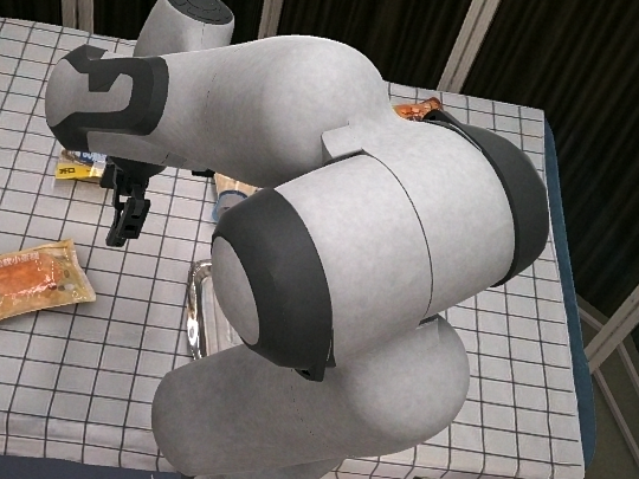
Question: How long would a straight line from the orange food packet @ (57, 271) to the surface at (595, 272) be?
Answer: 128 centimeters.

Question: Could you estimate how far the surface at (40, 50) is from the camera?
Answer: 153 centimeters.

Question: Estimate the distance that separates the surface at (40, 50) and the surface at (92, 349).
Answer: 57 centimeters.

Question: Quick sanity check: the surface at (92, 349) more than 60 centimeters out from the camera?
Answer: Yes.

Question: Which one is more distant from the lens: the orange food packet @ (57, 271) or the surface at (238, 10)?
Answer: The surface at (238, 10).

Question: Say the depth of the surface at (595, 272).
Answer: 207 centimeters.

Question: How far back from the lens is the surface at (156, 188)?
Answer: 141 centimeters.

